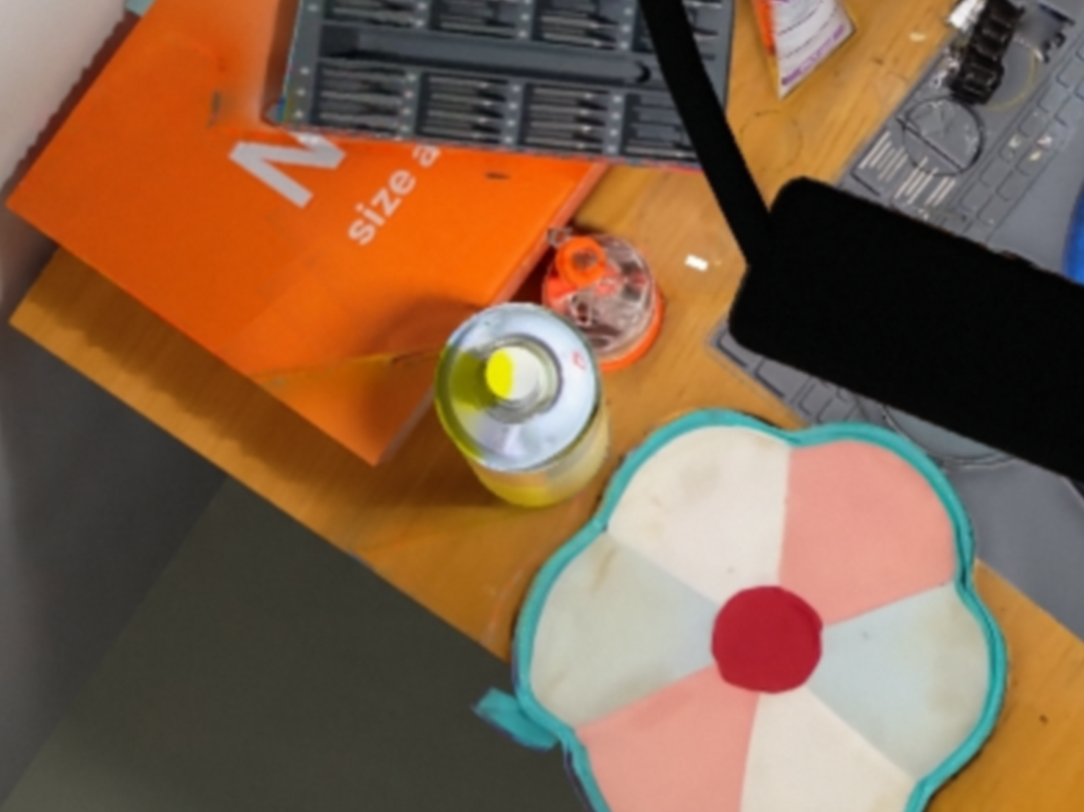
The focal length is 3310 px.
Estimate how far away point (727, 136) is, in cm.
92.2
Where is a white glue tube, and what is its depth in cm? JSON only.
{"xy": [818, 15], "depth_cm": 145.8}
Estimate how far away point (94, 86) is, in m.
1.425
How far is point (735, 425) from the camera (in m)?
1.491
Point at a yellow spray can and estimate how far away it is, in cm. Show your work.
Position in the image: (507, 400)
Opposite edges: (454, 440), (599, 368)
Size in pixels = sqrt((599 - 454)**2 + (440 - 368)**2) = 162 px
True size ~ 6.4 cm
Depth = focal length * true size / size in pixels = 3310 * 6.4 / 162 = 130.8 cm
